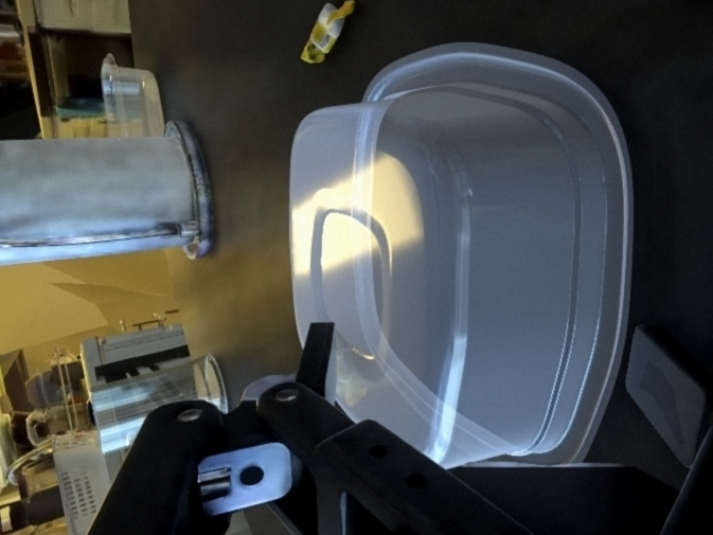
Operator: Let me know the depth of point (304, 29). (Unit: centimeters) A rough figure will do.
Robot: 33 cm
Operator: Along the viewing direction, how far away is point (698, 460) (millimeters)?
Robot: 84 mm
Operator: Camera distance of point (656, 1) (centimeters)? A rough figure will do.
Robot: 14 cm
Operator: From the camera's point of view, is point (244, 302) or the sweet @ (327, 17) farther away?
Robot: point (244, 302)
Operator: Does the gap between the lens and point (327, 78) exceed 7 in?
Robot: yes
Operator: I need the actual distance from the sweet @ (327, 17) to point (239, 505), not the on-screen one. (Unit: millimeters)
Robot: 252 mm
